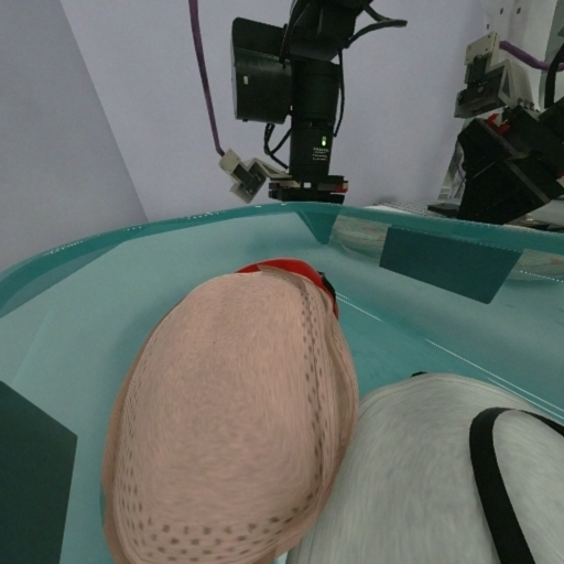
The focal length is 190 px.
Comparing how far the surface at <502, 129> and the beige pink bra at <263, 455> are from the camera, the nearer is the beige pink bra at <263, 455>.
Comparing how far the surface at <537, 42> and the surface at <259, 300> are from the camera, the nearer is the surface at <259, 300>.
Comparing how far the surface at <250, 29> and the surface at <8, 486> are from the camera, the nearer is the surface at <8, 486>.
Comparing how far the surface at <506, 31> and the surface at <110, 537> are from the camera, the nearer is the surface at <110, 537>.
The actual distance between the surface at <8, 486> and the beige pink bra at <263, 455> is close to 6.0 cm.
